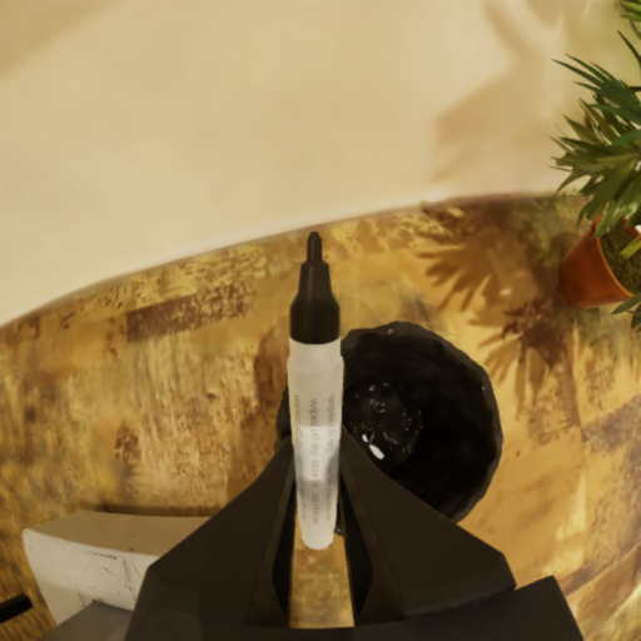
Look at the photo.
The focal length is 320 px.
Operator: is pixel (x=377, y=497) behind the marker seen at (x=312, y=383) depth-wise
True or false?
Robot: False
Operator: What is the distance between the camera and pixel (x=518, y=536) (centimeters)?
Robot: 48.8
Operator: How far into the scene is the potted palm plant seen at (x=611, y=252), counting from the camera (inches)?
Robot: 17.4
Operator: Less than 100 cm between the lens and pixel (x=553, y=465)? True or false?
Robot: True
